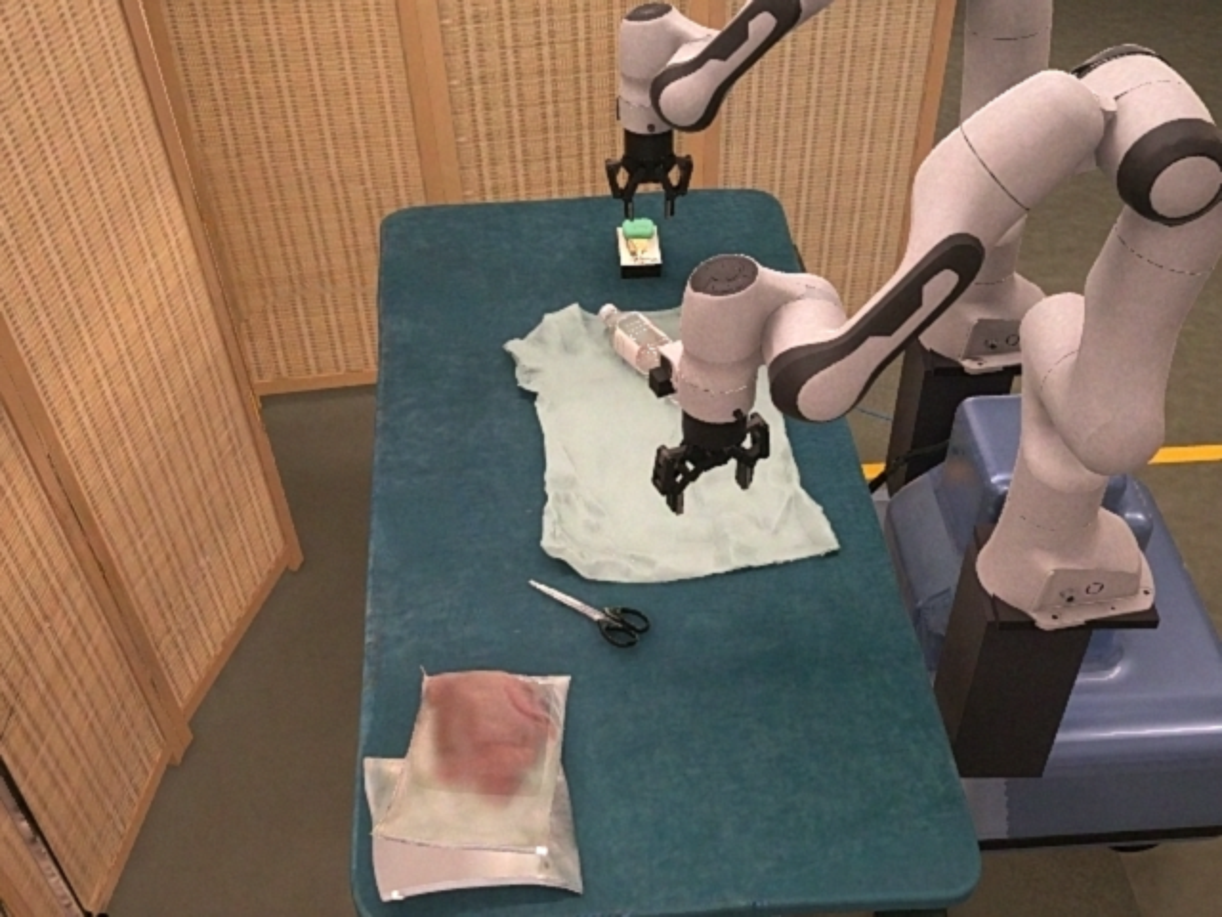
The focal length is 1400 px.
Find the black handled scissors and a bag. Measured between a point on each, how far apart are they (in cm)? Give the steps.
Black handled scissors: at (608, 623), depth ≈ 179.1 cm
Bag: at (466, 789), depth ≈ 156.1 cm
Difference across the image ≈ 22.2 cm
Depth difference = 179.1 - 156.1 = 23.0 cm
Total distance = √(difference across the image² + depth difference²) = √(22.2² + 23.0²) = 32.0 cm
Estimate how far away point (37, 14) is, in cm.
187.4
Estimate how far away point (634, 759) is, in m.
1.659
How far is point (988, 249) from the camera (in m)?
1.392
